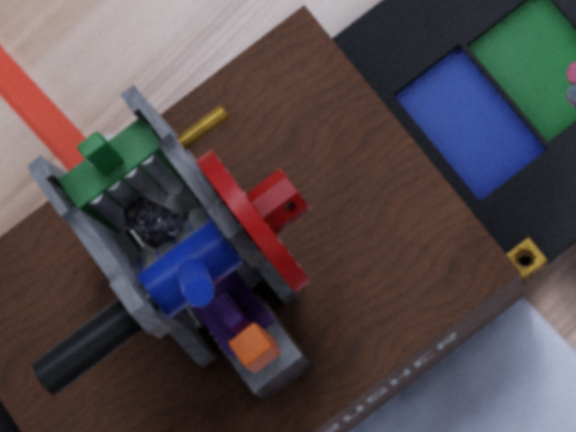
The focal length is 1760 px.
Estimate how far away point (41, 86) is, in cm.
103.2
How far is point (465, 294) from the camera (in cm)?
87.8
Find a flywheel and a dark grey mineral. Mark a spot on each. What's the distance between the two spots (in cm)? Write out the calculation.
Flywheel: pixel (271, 199), depth: about 80.7 cm
Dark grey mineral: pixel (148, 225), depth: about 83.8 cm
Offset in the image plane: about 6.0 cm
Depth offset = 83.8 - 80.7 = 3.1 cm
Total distance = sqrt(offset in the image plane^2 + depth offset^2) = sqrt(6.0^2 + 3.1^2) = 6.8 cm
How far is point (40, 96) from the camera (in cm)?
103.0
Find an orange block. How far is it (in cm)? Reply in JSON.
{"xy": [255, 342], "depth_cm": 80.9}
